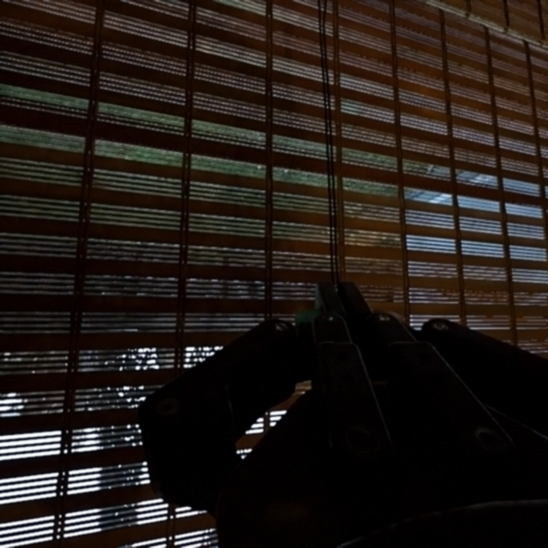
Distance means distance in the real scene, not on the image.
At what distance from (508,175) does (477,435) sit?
29.3 cm

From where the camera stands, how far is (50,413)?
0.16 metres

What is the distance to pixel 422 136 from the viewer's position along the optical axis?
26.3 cm

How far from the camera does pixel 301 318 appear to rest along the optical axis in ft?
0.45

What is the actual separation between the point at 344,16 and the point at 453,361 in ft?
0.84

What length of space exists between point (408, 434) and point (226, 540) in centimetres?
4.5

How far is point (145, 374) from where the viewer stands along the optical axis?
0.18 metres

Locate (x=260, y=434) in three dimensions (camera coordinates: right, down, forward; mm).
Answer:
(-8, 91, 195)

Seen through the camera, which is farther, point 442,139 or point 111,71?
point 442,139

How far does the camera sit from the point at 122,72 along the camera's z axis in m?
0.19

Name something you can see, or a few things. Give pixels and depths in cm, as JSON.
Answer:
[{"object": "brown woven blinds", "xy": [295, 40], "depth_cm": 23.7}]

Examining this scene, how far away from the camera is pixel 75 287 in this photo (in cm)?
17.3

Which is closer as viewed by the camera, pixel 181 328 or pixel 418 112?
pixel 181 328

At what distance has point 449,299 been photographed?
9.91 inches

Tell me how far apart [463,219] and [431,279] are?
60 mm

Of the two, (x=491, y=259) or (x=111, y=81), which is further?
(x=491, y=259)

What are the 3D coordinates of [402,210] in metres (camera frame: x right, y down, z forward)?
(0.093, -0.046, 0.248)

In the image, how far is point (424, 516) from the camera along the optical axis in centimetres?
4.0
